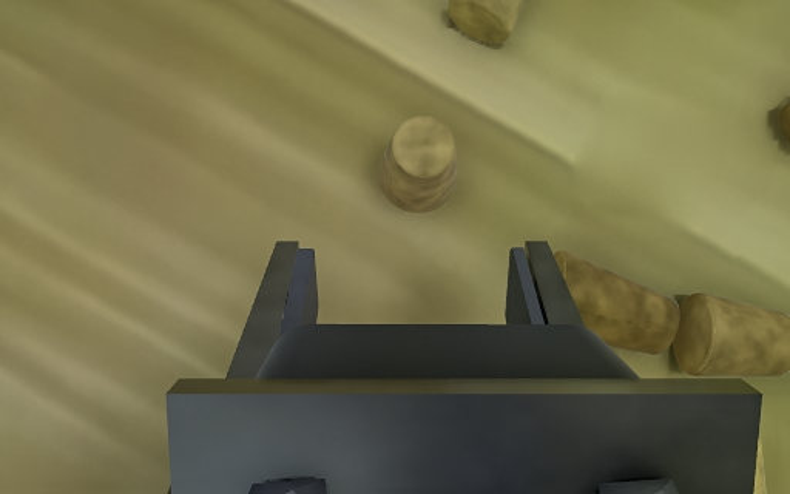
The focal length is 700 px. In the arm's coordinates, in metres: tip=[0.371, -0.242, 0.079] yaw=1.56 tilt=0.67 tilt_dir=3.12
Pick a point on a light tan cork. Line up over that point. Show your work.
Light tan cork: pixel (422, 175)
Spot straight below the gripper: (404, 287)
Gap right in the picture ≈ 0.003 m
Gap up in the picture ≈ 0.026 m
Picture right, in the arm's axes = (cos(yaw), sin(yaw)) = (cos(1.56), sin(1.56)) = (0.011, 1.000)
Picture up, in the arm's axes = (-sin(yaw), cos(yaw)) = (-1.000, 0.011)
Move = gap right · picture right + gap up · picture up = 0.003 · (0.011, 1.000) + 0.026 · (-1.000, 0.011) = (-0.026, 0.003) m
New position = tip + move = (0.371, -0.242) + (-0.026, 0.003) = (0.345, -0.239) m
Length of the move = √((-0.026)² + 0.003²) = 0.026 m
Lined up already (within 0.02 m)? 0.026 ≥ 0.02, so no
